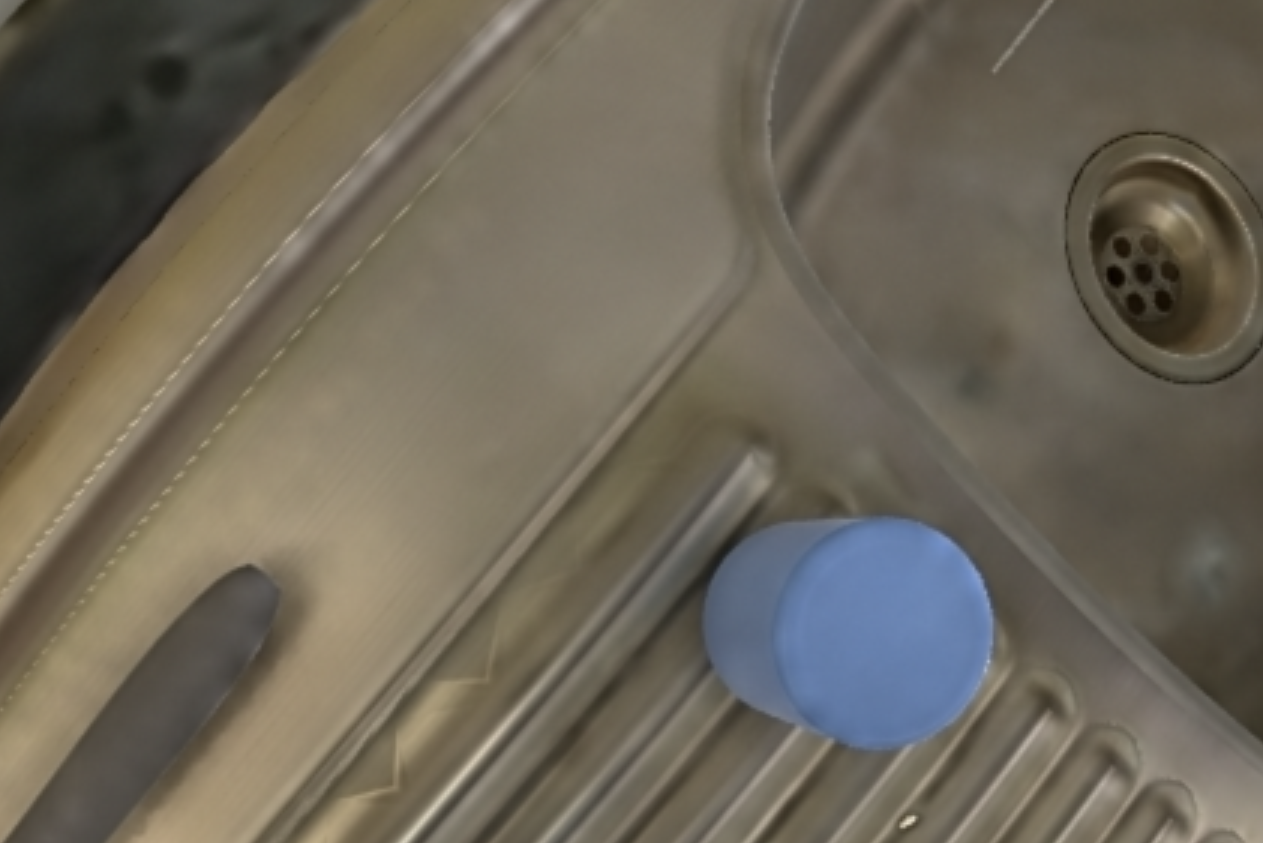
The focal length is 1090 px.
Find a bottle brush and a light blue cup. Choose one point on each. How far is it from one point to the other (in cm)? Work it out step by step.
Bottle brush: pixel (244, 613), depth ≈ 21.0 cm
Light blue cup: pixel (868, 655), depth ≈ 16.2 cm
Offset in the image plane ≈ 11.0 cm
Depth offset = 21.0 - 16.2 = 4.8 cm
Straight-line distance = √(offset in the image plane² + depth offset²) = √(11.0² + 4.8²) = 12.0 cm
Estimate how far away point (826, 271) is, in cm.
41.2
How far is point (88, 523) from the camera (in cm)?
21.8
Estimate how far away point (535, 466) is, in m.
0.232
